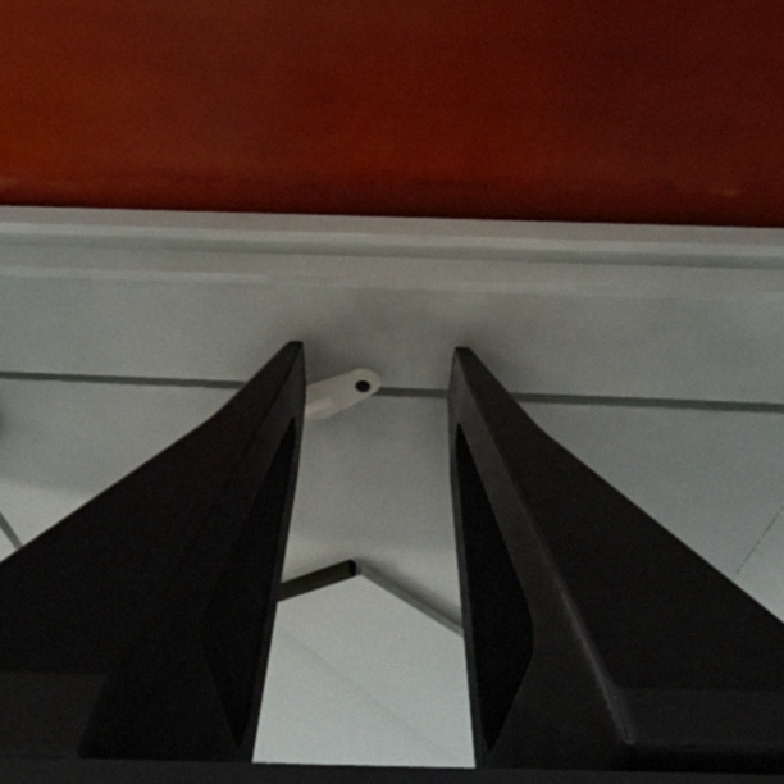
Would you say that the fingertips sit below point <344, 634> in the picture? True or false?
false

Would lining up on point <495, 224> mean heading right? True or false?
true

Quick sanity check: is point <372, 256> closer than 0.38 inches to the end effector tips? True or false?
false

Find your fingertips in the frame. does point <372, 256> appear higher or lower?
higher

